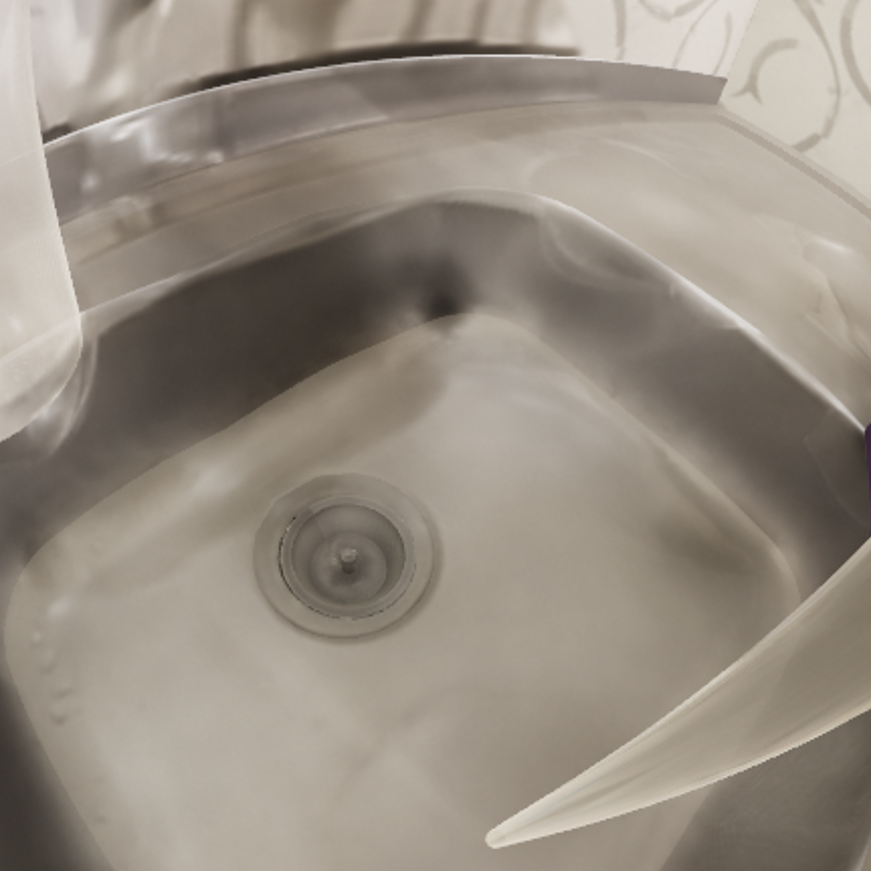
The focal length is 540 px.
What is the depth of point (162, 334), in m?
0.216
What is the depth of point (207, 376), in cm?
24.9
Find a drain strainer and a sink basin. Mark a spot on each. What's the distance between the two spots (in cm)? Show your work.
Drain strainer: at (366, 542), depth ≈ 29.6 cm
Sink basin: at (247, 336), depth ≈ 25.9 cm
Gap in the image plane ≈ 12.5 cm
Depth gap = 29.6 - 25.9 = 3.7 cm
Straight-line distance = √(gap in the image plane² + depth gap²) = √(12.5² + 3.7²) = 13.0 cm
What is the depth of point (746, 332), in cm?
26.8
